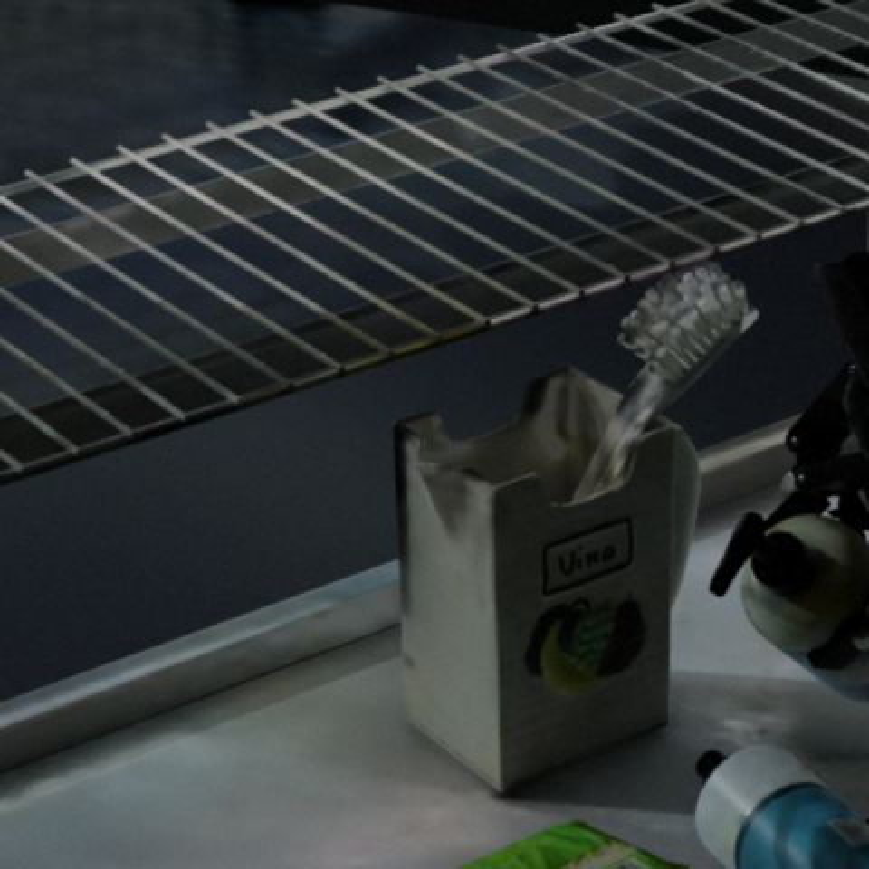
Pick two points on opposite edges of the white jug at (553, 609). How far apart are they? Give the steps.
Real size ≈ 20.4 cm
Edge pixels: (543, 373), (560, 767)
Size in pixels = √((560 - 543)² + (767 - 373)²) = 394 px
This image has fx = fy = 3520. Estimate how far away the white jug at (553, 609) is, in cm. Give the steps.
Depth = focal length × real size / size in pixels = 3520 × 20.4 / 394 = 182.3 cm
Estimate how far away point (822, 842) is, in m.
1.65
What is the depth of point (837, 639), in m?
1.66
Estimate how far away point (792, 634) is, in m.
1.66
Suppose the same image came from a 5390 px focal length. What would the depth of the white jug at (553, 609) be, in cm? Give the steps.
Depth = focal length × real size / size in pixels = 5390 × 20.4 / 394 = 279.1 cm
